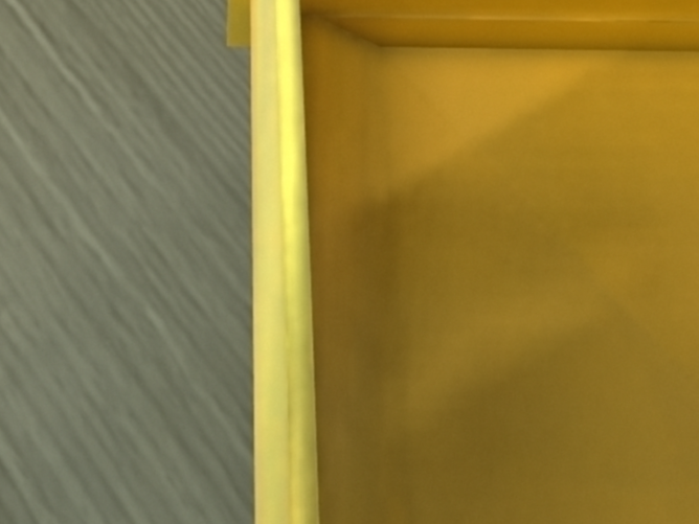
> Could you estimate how far the spot at (195, 111) is from the camera (cm)?
19.2
> Is the spot at (380, 55) in front of the spot at (110, 208), as seen from the camera? Answer yes or no.
yes
> Who is nearer to the camera, the spot at (112, 76) or the spot at (693, 162)?
spot at (693, 162)
> What's the camera depth reading for the spot at (579, 411) (cm)?
12.2
> Next, the distance between the spot at (195, 111) and the spot at (579, 411). Report lengths in cm.
10.7
